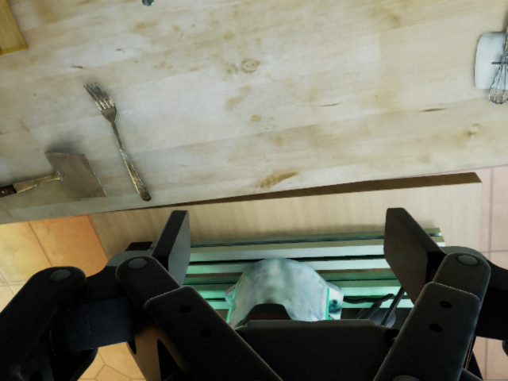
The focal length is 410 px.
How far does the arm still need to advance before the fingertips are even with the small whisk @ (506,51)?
Close to 0.34 m.
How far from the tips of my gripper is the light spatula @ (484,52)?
Around 0.43 m, I'd say.
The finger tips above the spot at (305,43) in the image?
No.
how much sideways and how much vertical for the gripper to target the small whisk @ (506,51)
Correction is 0.27 m to the right and 0.05 m up.
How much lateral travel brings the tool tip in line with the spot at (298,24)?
My estimate is 0.04 m to the right.
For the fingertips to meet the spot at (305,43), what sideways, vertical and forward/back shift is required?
0.05 m to the right, 0.06 m up and 0.39 m forward.
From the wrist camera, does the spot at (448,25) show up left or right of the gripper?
I'd say right.
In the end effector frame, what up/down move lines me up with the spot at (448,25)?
Jog 0.08 m up.
